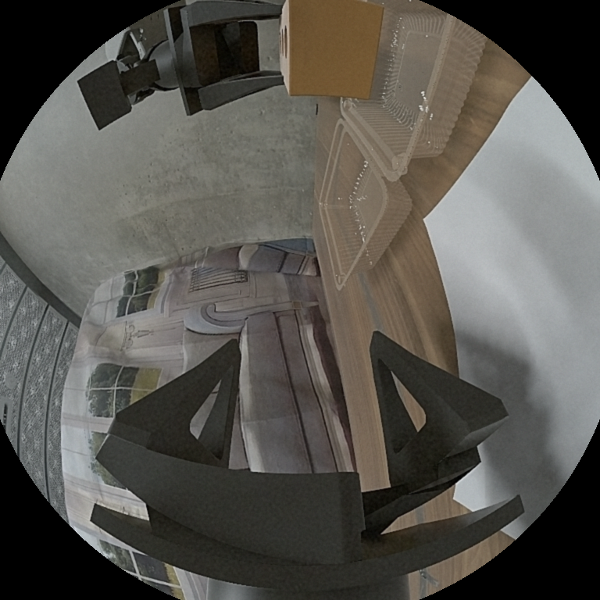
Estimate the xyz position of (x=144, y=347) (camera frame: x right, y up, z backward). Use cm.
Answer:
(-45.7, -13.9, -53.1)

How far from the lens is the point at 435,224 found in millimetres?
129

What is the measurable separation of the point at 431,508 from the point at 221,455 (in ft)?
0.647

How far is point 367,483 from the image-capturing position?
289 mm

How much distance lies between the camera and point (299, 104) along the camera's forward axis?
396 millimetres

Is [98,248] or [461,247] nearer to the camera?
[461,247]

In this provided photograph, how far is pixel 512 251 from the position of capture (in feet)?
0.225

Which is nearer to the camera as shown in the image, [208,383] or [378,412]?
[208,383]

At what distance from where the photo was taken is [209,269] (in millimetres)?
648

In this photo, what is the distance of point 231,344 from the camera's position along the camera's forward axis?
10.6 cm

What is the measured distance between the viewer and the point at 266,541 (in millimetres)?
24

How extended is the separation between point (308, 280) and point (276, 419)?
388 mm

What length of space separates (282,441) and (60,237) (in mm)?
1124

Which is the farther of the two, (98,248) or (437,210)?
(98,248)

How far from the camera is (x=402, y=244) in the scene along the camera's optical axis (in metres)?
0.183

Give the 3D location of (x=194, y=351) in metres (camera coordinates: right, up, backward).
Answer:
(-0.278, -0.135, -0.529)

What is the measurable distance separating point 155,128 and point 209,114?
0.154 metres

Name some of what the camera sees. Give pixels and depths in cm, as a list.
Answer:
- brown block (321, 49): 4.9 cm
